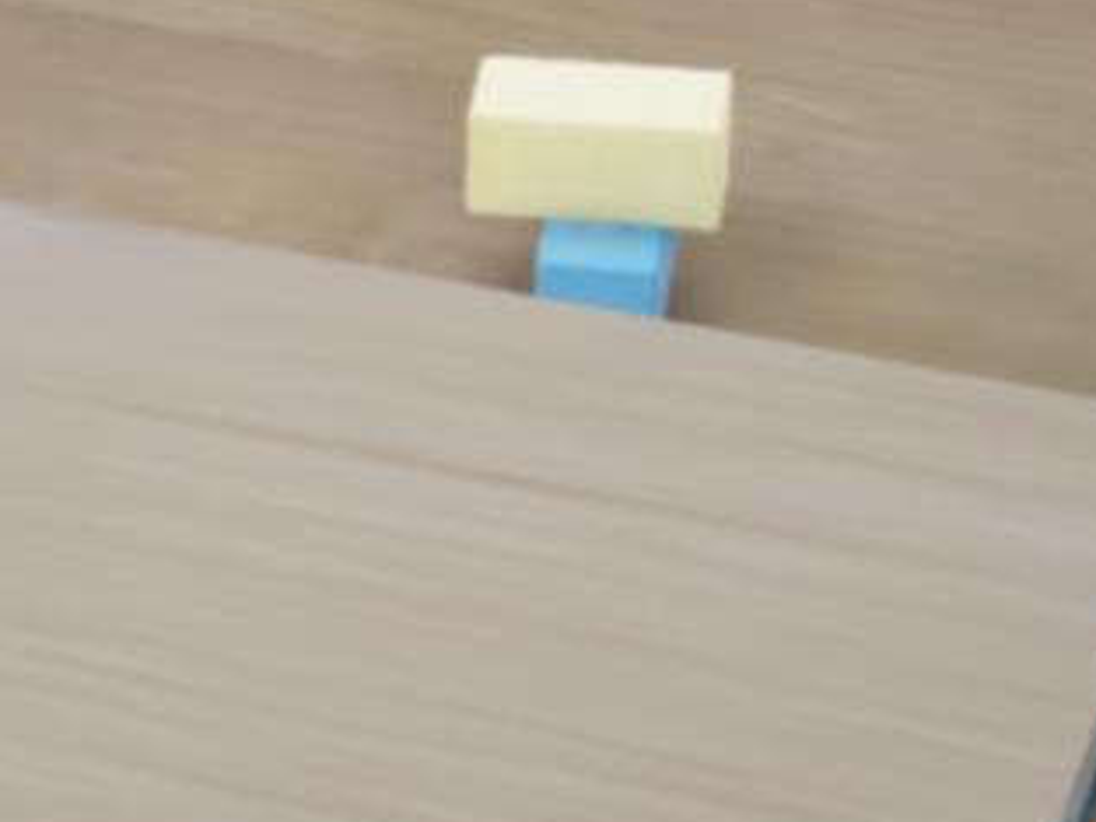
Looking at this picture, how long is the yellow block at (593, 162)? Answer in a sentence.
I'd guess 0.062 meters.
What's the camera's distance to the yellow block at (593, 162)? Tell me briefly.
Somewhere near 1.117 meters.
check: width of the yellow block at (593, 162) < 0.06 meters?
yes
